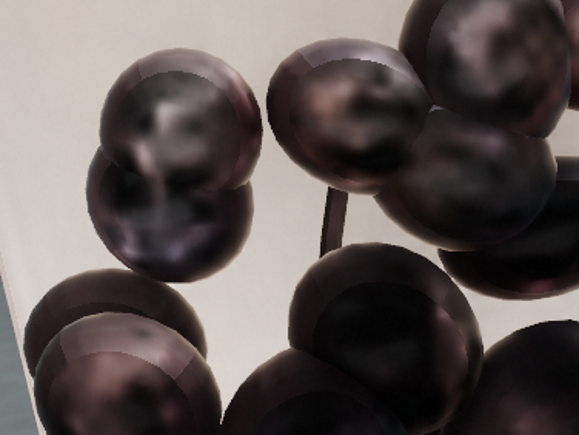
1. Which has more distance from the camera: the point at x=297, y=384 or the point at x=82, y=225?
It's the point at x=82, y=225.
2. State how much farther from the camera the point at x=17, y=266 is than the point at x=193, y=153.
Approximately 4.3in.
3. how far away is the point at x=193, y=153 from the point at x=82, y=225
About 4.4in apart.
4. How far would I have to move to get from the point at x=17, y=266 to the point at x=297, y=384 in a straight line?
Close to 5.1in.
